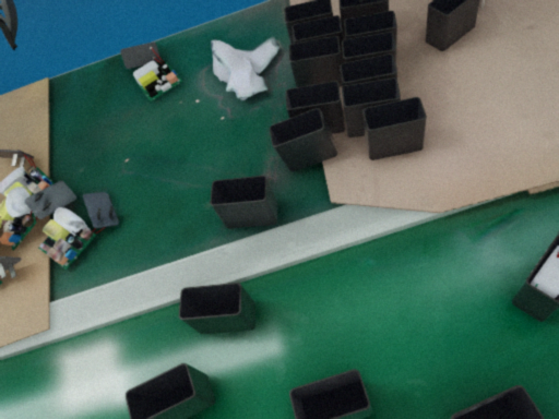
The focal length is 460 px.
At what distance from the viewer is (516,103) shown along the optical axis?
0.467 metres

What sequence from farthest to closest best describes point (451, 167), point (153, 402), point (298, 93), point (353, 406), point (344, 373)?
point (298, 93)
point (451, 167)
point (153, 402)
point (353, 406)
point (344, 373)

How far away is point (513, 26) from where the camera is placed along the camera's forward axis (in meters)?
0.517

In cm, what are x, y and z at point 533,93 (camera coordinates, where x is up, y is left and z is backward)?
(11.9, -25.9, -46.9)

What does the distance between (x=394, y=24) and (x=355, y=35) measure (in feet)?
0.150

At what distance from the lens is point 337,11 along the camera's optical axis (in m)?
0.591

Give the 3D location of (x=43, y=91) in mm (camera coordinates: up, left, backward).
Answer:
(165, 328, -638)

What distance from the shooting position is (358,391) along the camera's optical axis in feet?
1.230

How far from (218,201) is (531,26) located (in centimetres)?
39.7

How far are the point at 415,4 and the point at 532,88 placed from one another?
18.5cm

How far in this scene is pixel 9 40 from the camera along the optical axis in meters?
0.461

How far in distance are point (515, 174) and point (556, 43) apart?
0.177 meters

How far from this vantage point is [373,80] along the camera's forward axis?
460 millimetres

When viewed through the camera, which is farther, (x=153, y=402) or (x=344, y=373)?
(x=153, y=402)

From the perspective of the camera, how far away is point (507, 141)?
44.9 cm

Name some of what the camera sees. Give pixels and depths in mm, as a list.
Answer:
- black housing (453,20): 489 mm

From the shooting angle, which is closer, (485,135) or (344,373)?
(344,373)

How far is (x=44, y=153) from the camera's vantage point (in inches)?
22.70
